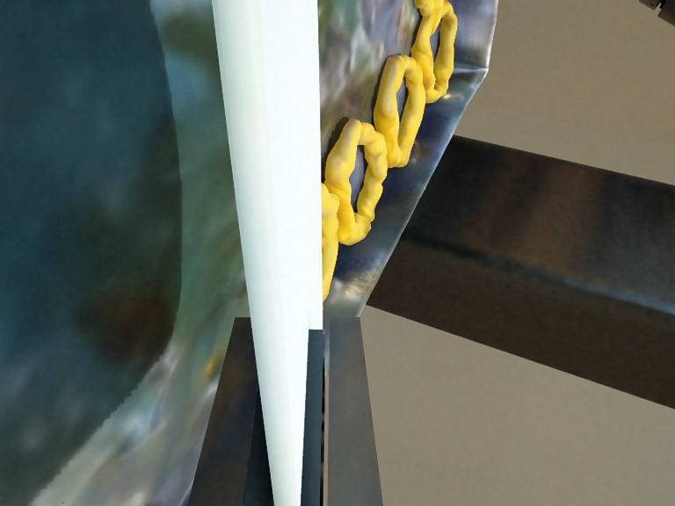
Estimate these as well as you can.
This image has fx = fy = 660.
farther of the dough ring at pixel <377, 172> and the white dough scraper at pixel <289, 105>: The dough ring.
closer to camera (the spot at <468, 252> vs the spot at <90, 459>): The spot at <90, 459>.
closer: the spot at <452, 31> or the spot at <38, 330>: The spot at <38, 330>.
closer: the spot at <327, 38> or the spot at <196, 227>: The spot at <196, 227>.
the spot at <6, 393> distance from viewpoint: 14.3 cm.
